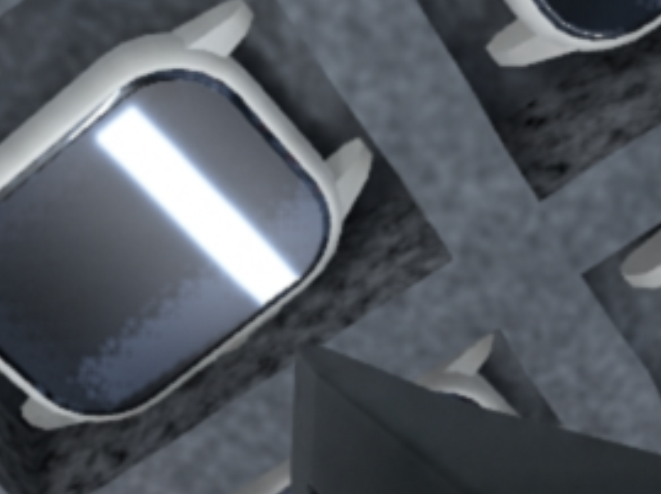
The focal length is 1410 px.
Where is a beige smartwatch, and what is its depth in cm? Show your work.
Pixel: (23, 264)
Edges: (34, 113), (236, 348)
Apparent size = sqrt((236 - 34)**2 + (348 - 113)**2) = 310 px
True size ~ 4.0 cm
Depth = focal length * true size / apparent size = 1410 * 4.0 / 310 = 18.2 cm
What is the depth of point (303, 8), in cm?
15.0
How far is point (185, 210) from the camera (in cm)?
16.8
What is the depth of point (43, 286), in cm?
17.0
